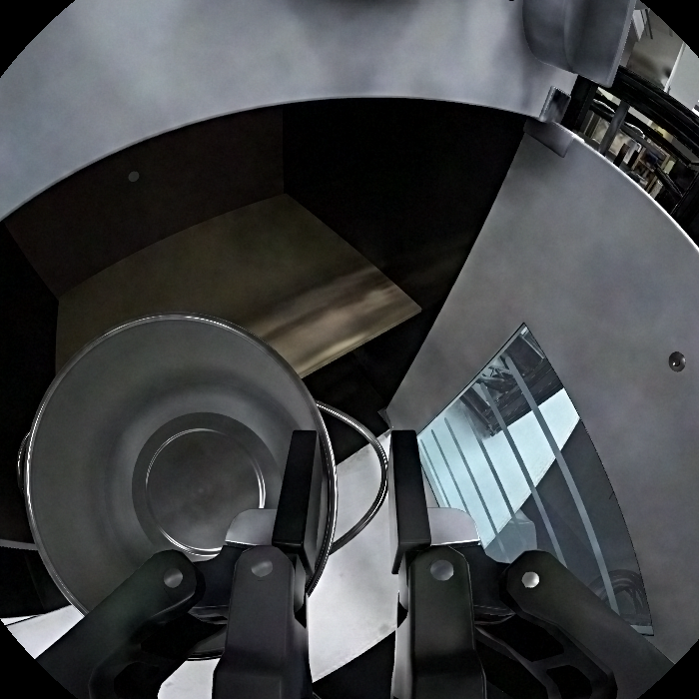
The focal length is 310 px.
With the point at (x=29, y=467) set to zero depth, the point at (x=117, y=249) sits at 19 centimetres.
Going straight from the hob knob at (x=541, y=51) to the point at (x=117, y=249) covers 37 centimetres.
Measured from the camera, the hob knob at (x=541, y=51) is 4 centimetres away.
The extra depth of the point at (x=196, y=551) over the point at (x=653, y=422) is 4 centimetres.
